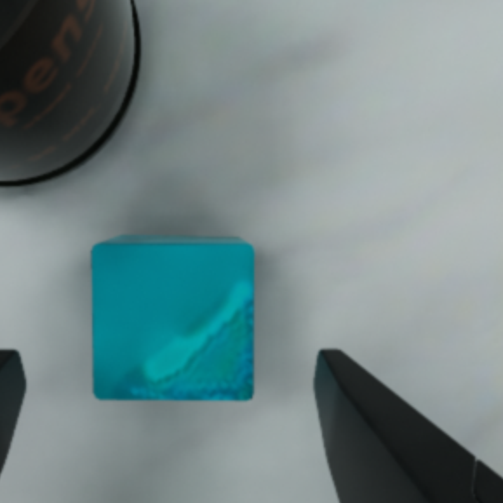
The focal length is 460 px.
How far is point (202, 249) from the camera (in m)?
0.106
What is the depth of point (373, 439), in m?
0.067
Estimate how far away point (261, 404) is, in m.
0.149
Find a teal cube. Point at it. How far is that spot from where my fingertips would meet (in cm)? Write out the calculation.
Where the fingertips would meet: at (169, 371), depth ≈ 9.5 cm
Teal cube: at (148, 321), depth ≈ 10.7 cm
Forward = object depth − fingertip depth = 10.7 − 9.5 = 1.2 cm
Right of the fingertips ≈ -0.6 cm
Down from the fingertips ≈ -0.9 cm
Total distance = √(forward² + right² + down²) = √(1.2² + (-0.6)² + (-0.9)²) = 1.6 cm
